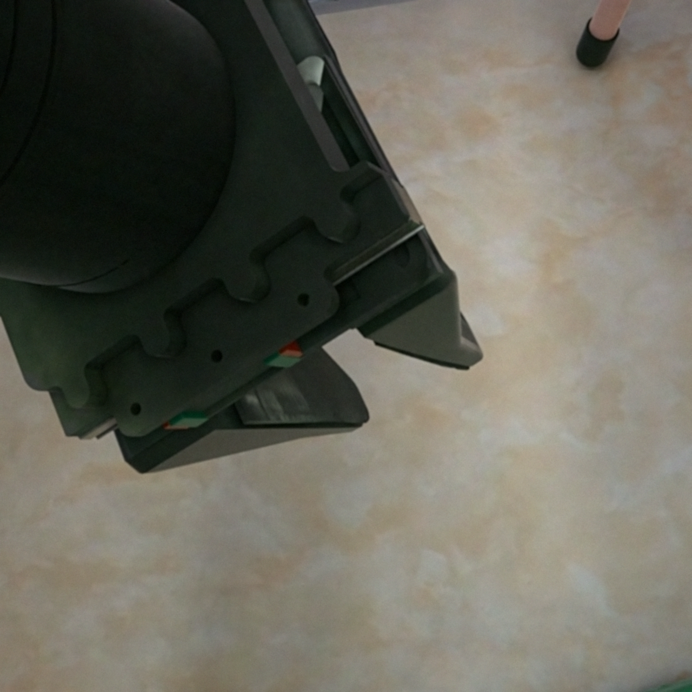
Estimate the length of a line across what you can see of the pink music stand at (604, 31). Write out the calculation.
True size ≈ 1.9 cm
Edges: (586, 23), (617, 37)
Apparent size = √((617 − 586)² + (37 − 23)²) = 34 px
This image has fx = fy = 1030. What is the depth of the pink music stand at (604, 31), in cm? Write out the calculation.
Distance from the camera = focal length × true size / apparent size = 1030 × 1.9 / 34 = 57.6 cm
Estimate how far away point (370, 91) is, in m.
0.629
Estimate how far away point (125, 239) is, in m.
0.172
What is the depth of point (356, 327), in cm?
19.9
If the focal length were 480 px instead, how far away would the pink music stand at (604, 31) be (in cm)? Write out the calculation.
Distance from the camera = focal length × true size / apparent size = 480 × 1.9 / 34 = 26.8 cm
